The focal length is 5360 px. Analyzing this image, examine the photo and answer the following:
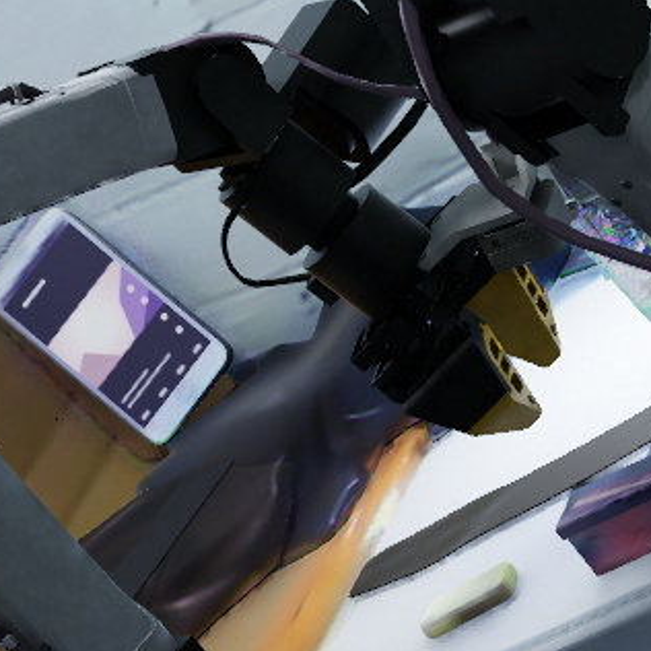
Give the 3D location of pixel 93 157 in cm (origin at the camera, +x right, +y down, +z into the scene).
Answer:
(-11.8, -8.6, 274.1)

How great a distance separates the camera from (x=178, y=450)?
11.232ft

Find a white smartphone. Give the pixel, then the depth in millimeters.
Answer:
(77, 266), 3473 millimeters

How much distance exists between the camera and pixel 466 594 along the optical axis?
295.5 cm

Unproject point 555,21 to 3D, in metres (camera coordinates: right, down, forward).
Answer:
(0.101, -0.133, 2.346)

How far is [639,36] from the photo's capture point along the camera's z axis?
7.812 feet

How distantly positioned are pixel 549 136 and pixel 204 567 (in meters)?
0.835

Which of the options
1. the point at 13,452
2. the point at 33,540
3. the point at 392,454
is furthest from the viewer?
the point at 13,452

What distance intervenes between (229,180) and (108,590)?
23.7cm

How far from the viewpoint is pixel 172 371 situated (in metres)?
3.455

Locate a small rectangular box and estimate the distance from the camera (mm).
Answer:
[610, 553], 2878 mm

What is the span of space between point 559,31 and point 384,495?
0.868 meters

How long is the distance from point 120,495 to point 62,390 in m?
0.087

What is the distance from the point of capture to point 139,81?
9.025 feet

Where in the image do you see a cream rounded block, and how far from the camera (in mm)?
(462, 596), 2957 mm

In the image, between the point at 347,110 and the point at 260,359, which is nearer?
the point at 347,110

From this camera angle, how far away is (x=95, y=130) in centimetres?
274.1

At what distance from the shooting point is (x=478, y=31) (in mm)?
2380

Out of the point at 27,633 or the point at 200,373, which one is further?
the point at 200,373

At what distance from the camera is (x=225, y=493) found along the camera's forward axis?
3.264 m
